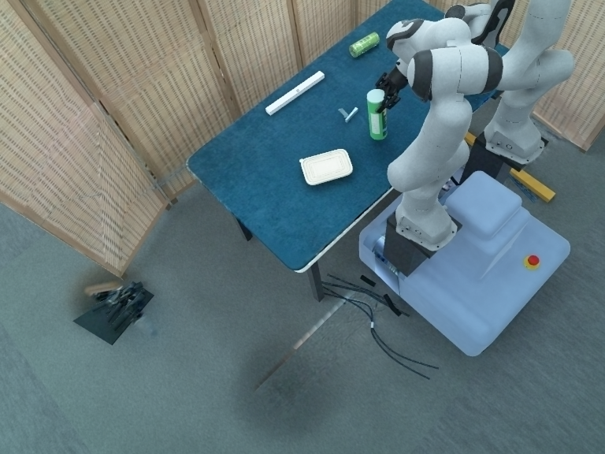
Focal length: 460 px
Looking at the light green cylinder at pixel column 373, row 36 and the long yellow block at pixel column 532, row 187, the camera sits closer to the light green cylinder.
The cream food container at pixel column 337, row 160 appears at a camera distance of 1.78 metres.
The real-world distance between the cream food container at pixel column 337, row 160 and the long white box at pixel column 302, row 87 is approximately 0.43 metres.
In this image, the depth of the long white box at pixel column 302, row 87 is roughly 2.00 metres.
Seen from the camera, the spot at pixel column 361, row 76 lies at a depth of 2.02 metres.
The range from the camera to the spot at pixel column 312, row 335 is 2.23 metres.
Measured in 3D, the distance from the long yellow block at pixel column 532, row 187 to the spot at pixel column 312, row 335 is 1.40 metres.
